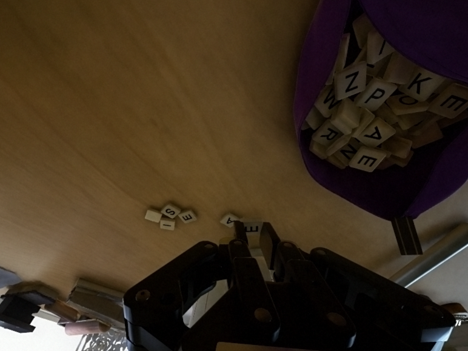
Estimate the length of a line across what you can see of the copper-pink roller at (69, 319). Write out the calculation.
Actual size ≈ 13.0 cm
Endpoints: (44, 308), (98, 333)
Apparent size = √((98 − 44)² + (333 − 308)²) = 60 px
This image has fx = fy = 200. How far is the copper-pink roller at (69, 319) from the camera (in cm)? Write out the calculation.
Depth = focal length × actual size / apparent size = 200 × 13.0 / 60 = 43.3 cm
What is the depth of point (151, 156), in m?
0.208
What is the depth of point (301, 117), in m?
0.147
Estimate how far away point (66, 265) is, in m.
0.361
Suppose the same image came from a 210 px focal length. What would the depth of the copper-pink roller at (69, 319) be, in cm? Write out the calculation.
Depth = focal length × actual size / apparent size = 210 × 13.0 / 60 = 45.5 cm
